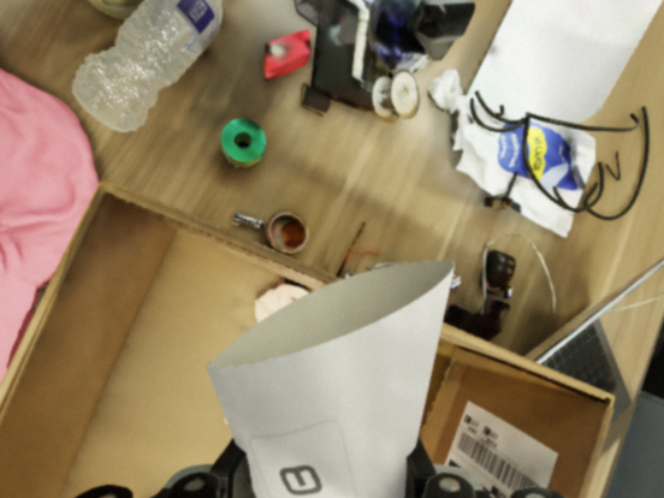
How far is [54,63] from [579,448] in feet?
1.974

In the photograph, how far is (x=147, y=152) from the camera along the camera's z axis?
40.9 cm

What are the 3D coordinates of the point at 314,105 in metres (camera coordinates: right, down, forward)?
(-0.022, -0.182, 0.454)

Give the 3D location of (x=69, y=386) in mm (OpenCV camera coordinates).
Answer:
(-165, 87, 224)

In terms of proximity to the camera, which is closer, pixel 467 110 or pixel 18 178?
pixel 18 178

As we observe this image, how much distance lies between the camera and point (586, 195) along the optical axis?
603mm

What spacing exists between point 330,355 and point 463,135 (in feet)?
1.645

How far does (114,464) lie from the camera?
1.265 ft

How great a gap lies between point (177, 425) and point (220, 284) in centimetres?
16.7

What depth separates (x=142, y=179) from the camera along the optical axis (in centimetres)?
40.7

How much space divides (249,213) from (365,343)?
370 mm

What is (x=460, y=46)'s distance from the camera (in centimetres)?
53.2

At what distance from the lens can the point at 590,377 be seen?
1.932 ft

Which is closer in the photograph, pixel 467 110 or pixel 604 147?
pixel 467 110

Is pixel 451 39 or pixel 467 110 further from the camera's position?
pixel 467 110

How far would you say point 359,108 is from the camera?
18.82 inches

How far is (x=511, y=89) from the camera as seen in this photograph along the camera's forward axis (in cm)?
51.6
